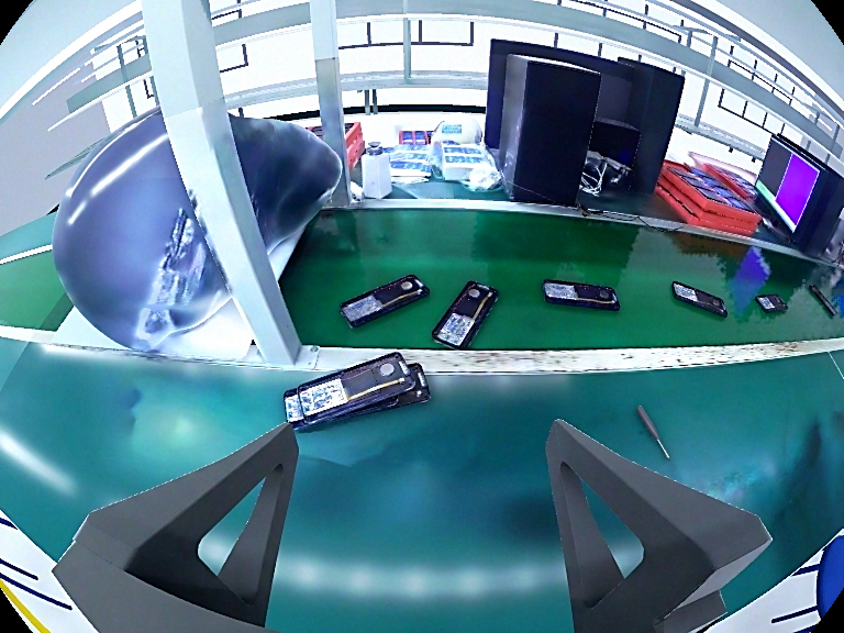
the stacked phone housing located at column 313, row 403 distance (gripper tips) (cm): 29.9
the spot at column 267, row 268 distance (gripper tips) (cm): 31.3
the spot at column 175, row 466 distance (gripper tips) (cm): 40.8
the opened phone housing located at column 466, row 306 distance (gripper tips) (cm): 41.9
the spot at column 554, row 575 distance (gripper tips) (cm): 29.6
